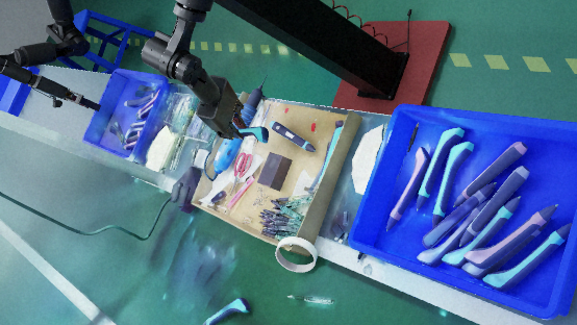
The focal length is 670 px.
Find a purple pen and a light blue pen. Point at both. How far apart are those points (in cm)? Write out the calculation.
Purple pen: at (512, 185), depth ≈ 111.7 cm
Light blue pen: at (457, 155), depth ≈ 122.8 cm
Gap in the image plane ≈ 8.3 cm
Depth gap = 122.8 - 111.7 = 11.1 cm
Total distance = √(gap in the image plane² + depth gap²) = √(8.3² + 11.1²) = 13.9 cm
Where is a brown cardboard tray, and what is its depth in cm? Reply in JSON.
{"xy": [312, 222], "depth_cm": 142.8}
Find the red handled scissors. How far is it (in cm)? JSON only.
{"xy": [245, 158], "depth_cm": 172.1}
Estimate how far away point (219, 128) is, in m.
1.451
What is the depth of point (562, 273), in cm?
95.8
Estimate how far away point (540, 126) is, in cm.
108.3
